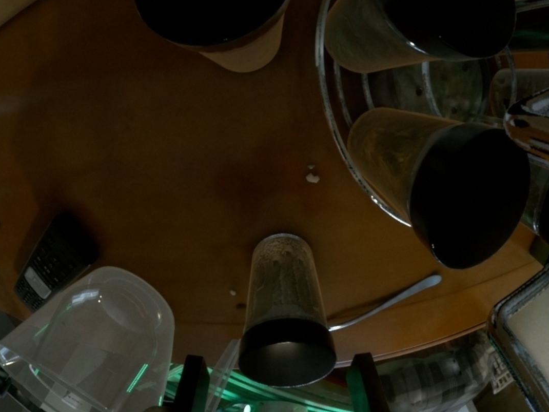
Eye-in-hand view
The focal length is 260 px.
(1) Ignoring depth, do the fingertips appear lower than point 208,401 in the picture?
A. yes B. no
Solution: B
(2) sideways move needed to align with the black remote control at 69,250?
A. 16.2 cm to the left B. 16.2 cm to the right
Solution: A
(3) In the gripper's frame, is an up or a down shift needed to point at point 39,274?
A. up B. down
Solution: B
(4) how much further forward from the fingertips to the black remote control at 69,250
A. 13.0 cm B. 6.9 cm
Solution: B
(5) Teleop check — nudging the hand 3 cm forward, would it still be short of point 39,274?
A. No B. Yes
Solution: B
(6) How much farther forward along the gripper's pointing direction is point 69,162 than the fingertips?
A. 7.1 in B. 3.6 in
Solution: B
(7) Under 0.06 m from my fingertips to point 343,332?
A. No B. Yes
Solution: A
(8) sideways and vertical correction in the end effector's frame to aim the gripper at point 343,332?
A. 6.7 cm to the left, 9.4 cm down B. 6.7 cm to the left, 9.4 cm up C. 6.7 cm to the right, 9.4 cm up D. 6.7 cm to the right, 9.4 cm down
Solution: D
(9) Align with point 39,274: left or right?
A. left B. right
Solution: A
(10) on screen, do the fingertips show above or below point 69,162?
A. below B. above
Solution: A
